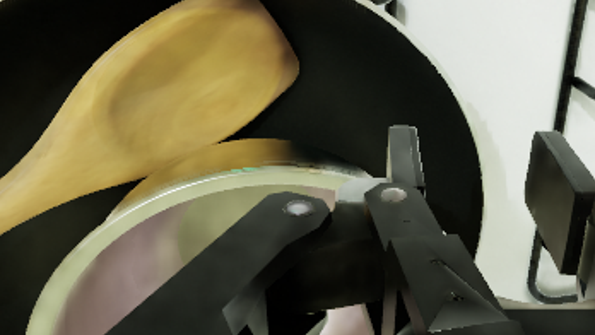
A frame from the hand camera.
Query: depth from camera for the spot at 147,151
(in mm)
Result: 284
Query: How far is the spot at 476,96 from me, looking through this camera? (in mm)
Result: 348
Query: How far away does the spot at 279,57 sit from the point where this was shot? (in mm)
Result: 284
